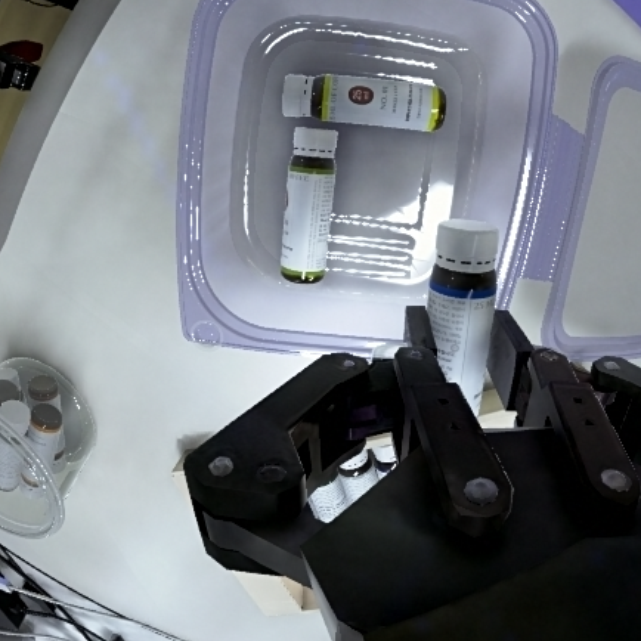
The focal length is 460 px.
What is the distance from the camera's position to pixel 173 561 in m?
0.371

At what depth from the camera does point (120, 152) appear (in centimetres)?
23.7

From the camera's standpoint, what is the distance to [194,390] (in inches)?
11.61

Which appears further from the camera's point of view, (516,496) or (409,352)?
(409,352)

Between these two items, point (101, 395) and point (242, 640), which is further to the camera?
point (242, 640)

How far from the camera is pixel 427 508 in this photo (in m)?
0.076

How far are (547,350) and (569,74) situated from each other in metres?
0.185

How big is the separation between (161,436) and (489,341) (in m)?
0.245

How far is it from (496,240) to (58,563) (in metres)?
0.509

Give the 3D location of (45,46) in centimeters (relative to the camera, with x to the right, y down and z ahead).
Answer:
(-65.9, -62.2, 81.7)

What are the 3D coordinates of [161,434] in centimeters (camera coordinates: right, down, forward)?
(-11.3, 8.2, 31.1)

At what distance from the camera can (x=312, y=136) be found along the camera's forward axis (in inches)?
8.18

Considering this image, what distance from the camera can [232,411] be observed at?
0.984 ft

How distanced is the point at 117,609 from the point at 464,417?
1.705ft

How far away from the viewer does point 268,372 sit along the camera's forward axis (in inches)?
11.31

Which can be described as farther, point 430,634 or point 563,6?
point 563,6

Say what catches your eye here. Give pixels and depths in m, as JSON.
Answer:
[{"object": "small bottle", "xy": [361, 105], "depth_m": 0.200}, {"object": "clear plastic container", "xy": [53, 434], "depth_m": 0.258}]

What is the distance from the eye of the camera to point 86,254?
0.261 meters
